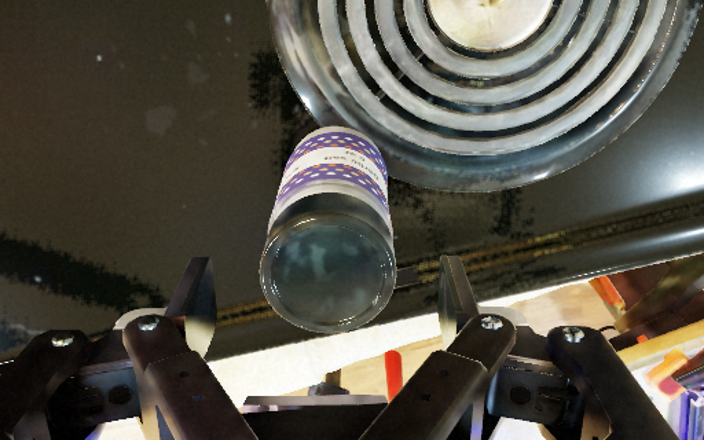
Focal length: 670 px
### Quick one: fingertip distance to the surface at (215, 272)?
roughly 14.4 cm

### If I'm looking through this camera, how far away is the surface at (558, 190)?
roughly 32.6 cm

### Need to align with the surface at (318, 112): what's my horizontal and vertical correction?
0.8 cm to the left, 2.5 cm up

